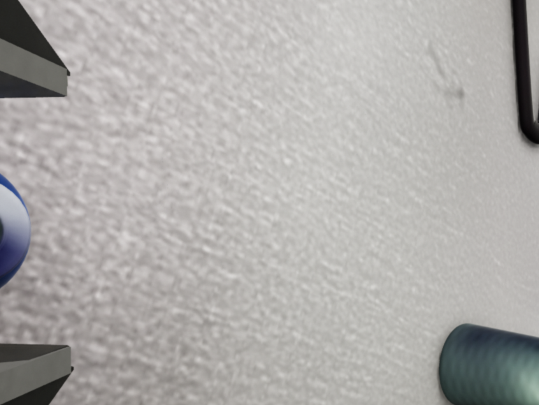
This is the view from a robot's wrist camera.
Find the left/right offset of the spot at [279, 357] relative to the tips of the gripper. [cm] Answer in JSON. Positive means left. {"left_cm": -2.7}
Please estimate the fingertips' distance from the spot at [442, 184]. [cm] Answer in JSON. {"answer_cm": 30.6}
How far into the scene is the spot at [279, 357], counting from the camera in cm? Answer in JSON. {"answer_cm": 32.9}
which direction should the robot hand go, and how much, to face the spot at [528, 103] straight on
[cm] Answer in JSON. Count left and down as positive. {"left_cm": -17.9, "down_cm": -8.7}
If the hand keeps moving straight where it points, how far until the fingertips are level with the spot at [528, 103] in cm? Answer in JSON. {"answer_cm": 35.1}
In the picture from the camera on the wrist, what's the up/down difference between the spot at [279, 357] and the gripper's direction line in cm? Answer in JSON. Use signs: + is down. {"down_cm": 6.7}
